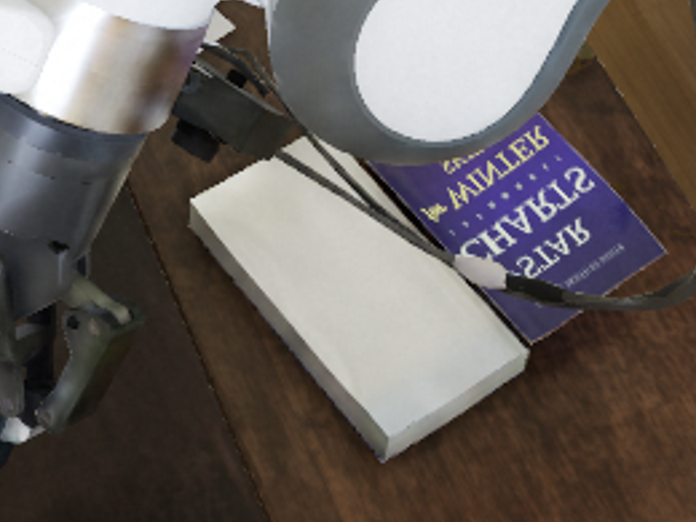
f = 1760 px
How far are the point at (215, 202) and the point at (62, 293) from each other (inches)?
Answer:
14.3 in
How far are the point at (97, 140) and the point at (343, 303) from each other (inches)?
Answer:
15.0 in
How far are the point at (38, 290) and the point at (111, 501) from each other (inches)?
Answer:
11.9 in
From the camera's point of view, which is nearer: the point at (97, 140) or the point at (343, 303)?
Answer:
the point at (97, 140)
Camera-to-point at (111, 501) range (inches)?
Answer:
38.3 in
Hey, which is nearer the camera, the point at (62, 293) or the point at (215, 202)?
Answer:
the point at (62, 293)
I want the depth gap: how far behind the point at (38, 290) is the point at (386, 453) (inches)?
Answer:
11.8 in
